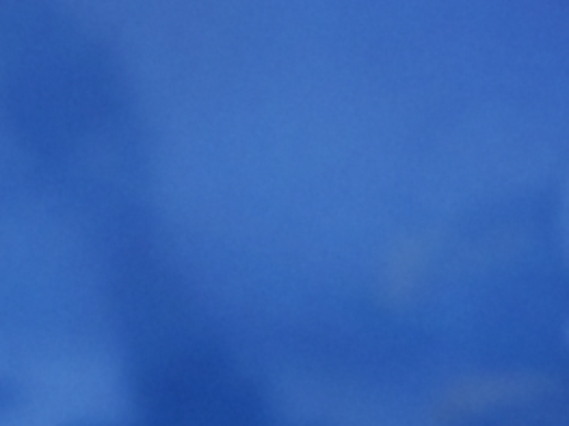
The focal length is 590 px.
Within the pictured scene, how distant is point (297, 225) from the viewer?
0.116 meters

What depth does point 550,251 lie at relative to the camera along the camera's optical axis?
123 millimetres

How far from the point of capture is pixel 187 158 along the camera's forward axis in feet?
0.375

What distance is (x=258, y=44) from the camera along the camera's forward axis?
119mm

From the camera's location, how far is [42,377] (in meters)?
0.104

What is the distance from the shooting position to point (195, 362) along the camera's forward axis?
0.110 metres

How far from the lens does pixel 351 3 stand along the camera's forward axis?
0.404 ft

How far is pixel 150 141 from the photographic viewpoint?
0.114 meters

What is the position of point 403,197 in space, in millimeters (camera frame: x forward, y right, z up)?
(120, 21, 1)

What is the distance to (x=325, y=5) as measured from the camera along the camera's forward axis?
122mm

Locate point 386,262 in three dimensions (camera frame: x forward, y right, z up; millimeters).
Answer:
(118, 18, -11)

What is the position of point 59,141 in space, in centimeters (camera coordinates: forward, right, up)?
(11.1, -4.4, 1.3)
